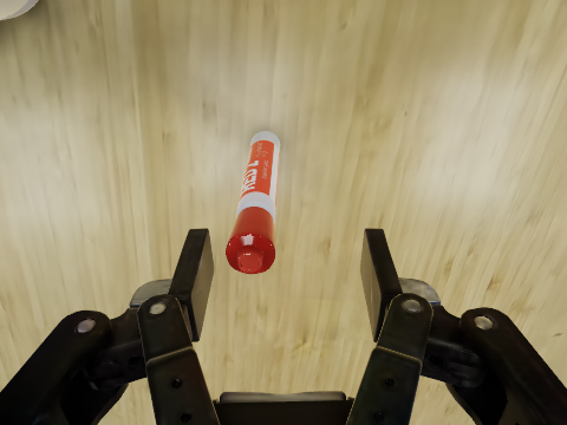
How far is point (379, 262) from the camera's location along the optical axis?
0.14 metres

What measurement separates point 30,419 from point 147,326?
0.103 ft

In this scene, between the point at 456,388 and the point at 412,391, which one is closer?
the point at 412,391

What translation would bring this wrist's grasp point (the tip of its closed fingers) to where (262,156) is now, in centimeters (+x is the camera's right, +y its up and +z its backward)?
(-1.2, 4.0, -4.7)

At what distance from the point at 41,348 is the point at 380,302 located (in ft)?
0.31

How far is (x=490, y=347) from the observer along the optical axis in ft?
0.35

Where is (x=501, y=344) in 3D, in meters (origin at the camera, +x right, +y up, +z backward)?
(0.056, -0.034, -0.106)

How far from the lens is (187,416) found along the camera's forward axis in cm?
8.9

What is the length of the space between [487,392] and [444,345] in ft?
0.07

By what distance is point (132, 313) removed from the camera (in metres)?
0.13

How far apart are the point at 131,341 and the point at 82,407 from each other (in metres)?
0.02

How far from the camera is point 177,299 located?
128mm

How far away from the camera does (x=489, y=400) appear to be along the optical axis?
0.385 feet

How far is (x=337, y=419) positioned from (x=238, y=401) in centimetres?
2.3

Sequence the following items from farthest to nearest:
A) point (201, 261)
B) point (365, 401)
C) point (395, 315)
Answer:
point (201, 261), point (395, 315), point (365, 401)

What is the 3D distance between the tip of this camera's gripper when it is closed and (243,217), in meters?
0.02

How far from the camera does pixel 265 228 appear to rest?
156 mm

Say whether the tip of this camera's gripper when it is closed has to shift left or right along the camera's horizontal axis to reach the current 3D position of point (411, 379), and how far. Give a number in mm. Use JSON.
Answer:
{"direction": "right", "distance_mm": 27}

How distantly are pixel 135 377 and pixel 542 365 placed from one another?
10.8cm

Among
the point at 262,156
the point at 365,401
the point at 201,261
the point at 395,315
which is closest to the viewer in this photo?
the point at 365,401

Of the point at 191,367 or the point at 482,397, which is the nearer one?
the point at 191,367

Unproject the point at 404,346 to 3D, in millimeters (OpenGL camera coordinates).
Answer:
(31, -34, -106)

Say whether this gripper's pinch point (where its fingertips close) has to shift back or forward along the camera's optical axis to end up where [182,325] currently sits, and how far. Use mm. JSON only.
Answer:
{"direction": "back", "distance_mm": 54}

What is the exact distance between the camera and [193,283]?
0.13m

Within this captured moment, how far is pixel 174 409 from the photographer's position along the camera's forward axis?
8.9cm

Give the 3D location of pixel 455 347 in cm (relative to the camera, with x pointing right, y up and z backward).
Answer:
(4.7, -3.7, -11.3)

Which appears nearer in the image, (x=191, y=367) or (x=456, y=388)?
(x=191, y=367)
